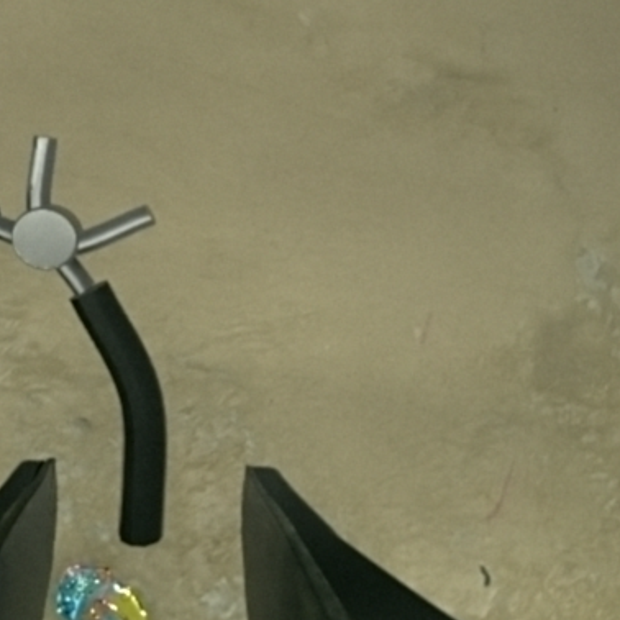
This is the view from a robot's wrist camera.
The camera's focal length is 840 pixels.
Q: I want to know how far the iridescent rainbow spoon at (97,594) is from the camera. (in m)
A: roughly 0.276 meters
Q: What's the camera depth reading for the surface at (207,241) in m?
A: roughly 0.348 meters
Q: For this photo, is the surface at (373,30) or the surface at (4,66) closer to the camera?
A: the surface at (4,66)
